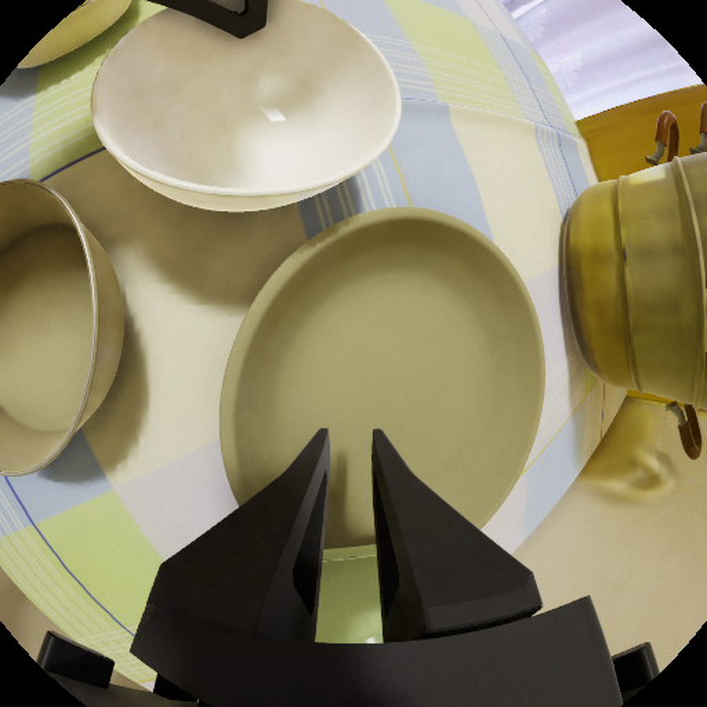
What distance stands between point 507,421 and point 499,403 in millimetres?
15

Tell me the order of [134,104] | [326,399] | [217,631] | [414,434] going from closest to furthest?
[217,631]
[134,104]
[326,399]
[414,434]

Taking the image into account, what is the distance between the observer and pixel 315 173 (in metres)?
0.121

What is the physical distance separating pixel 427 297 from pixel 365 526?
14.7 centimetres

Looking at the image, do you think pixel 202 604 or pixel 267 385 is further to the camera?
pixel 267 385

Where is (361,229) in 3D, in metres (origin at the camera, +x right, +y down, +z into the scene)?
(0.003, -0.054, 0.125)

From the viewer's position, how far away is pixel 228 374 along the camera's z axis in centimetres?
10.5

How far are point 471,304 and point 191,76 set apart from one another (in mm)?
216

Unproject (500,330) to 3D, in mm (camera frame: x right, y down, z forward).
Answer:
(103, -16, 197)

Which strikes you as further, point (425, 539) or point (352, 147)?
point (352, 147)

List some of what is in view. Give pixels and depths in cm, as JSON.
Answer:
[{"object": "white bowl", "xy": [275, 140], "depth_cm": 12.5}, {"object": "steamer pot", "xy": [628, 344], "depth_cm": 19.3}]

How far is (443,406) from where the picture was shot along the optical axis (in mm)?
192

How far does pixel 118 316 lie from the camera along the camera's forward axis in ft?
0.325

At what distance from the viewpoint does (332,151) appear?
0.123 meters

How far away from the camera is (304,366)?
5.97 inches

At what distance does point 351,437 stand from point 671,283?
0.265m

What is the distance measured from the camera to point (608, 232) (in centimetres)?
18.8

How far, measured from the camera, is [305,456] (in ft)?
0.263
